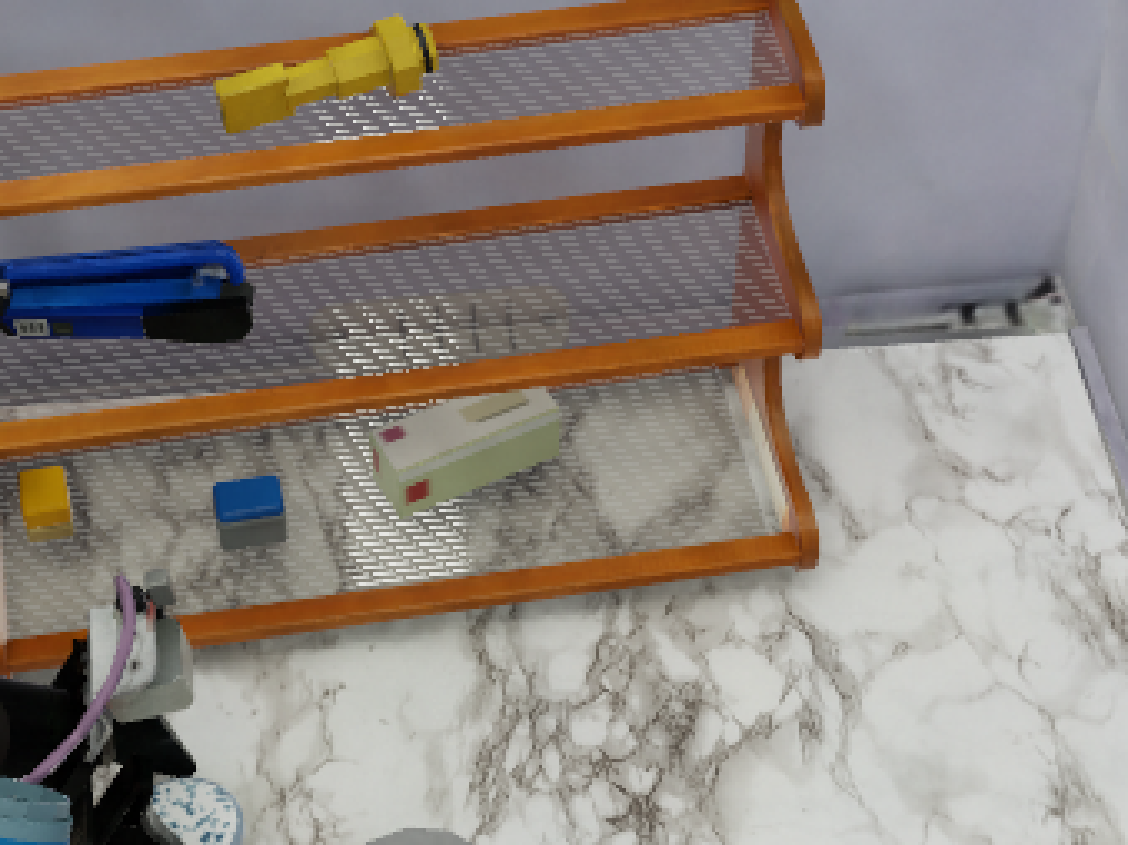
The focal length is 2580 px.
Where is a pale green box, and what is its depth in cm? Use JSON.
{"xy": [504, 437], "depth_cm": 153.8}
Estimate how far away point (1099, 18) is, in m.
1.540
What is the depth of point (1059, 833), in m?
1.425
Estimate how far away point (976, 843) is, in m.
1.422
